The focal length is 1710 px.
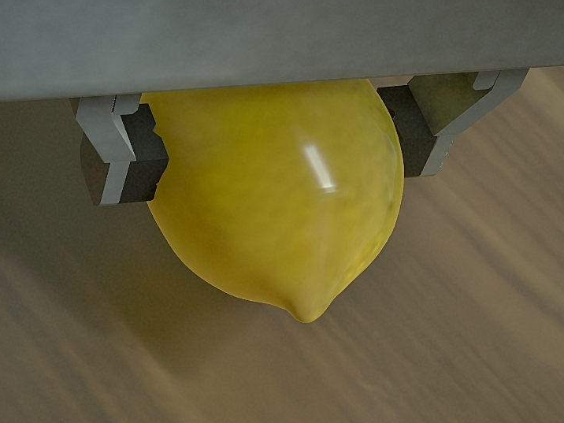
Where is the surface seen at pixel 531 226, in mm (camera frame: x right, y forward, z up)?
(71, 485, -4)

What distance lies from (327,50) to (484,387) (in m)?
0.12

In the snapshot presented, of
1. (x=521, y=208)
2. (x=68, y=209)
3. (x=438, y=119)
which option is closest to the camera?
(x=438, y=119)

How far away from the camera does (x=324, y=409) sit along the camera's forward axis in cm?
42.3

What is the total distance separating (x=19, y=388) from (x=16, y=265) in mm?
38

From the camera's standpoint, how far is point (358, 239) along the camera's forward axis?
15.30 inches

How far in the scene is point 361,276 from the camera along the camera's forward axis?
0.46 meters

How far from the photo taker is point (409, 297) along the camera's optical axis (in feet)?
1.49

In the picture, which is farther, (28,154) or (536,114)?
(536,114)

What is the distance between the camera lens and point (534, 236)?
48.2cm

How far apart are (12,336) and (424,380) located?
105 mm

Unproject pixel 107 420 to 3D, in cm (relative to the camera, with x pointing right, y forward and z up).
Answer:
(-4.1, 40.4, -4.9)

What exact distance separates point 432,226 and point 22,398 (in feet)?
0.43

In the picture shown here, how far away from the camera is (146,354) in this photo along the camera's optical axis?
0.42 meters

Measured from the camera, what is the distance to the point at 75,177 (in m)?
0.45

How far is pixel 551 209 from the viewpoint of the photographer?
0.49m

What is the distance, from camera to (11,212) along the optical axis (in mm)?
440

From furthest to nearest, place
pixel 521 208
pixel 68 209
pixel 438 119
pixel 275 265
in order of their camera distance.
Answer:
1. pixel 521 208
2. pixel 68 209
3. pixel 438 119
4. pixel 275 265

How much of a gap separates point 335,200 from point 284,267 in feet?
0.06

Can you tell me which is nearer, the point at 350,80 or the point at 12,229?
the point at 350,80

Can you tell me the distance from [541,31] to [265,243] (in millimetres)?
78

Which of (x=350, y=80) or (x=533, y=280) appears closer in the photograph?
(x=350, y=80)

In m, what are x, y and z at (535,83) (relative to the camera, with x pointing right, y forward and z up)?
(0.078, 0.527, 0.039)
